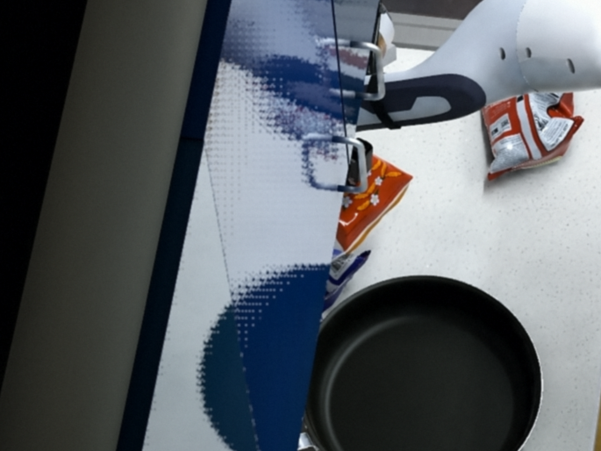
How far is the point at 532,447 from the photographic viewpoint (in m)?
4.011

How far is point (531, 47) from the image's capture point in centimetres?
359.0

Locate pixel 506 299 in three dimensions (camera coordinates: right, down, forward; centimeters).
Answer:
(24.1, 8.7, 410.1)

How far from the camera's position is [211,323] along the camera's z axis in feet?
9.050

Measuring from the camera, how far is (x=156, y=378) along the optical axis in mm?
2528

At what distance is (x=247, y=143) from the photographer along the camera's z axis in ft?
9.320

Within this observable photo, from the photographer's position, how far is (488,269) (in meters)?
4.120

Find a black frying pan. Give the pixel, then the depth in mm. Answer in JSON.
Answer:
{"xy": [466, 368], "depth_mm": 4058}

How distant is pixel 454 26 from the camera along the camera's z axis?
428.0 cm

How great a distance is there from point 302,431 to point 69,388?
1.750 m

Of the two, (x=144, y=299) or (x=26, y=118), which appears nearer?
(x=26, y=118)

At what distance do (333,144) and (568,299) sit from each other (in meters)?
0.763

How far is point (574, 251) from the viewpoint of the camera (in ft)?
13.533

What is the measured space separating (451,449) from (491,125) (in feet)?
1.362

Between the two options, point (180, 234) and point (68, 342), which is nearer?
point (68, 342)

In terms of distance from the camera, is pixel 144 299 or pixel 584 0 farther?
pixel 584 0

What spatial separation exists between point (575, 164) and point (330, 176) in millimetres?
827

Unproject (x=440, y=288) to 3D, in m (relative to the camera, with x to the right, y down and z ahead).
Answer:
(0.162, 0.073, 4.060)
